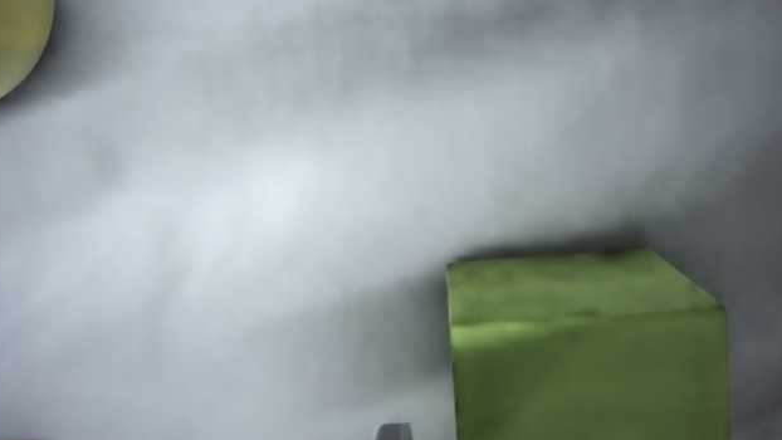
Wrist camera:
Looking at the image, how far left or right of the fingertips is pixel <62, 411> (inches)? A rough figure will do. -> 5 inches to the left to line up with pixel <62, 411>.
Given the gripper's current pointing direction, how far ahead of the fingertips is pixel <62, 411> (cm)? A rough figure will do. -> Around 4 centimeters to go.
